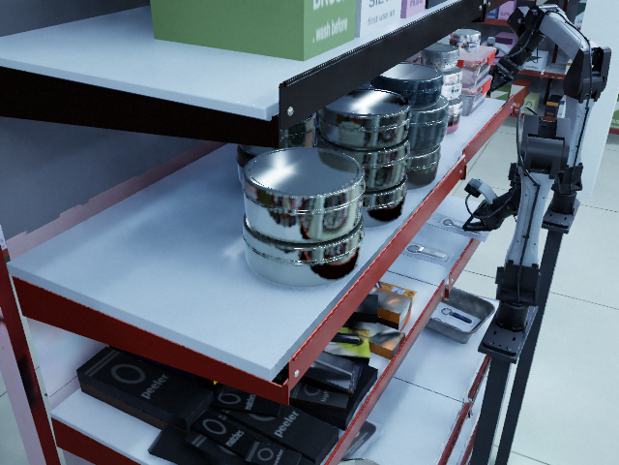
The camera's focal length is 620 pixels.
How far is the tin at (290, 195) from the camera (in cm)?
88.3
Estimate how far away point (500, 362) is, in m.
1.379
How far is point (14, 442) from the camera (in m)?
2.425
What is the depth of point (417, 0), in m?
1.037
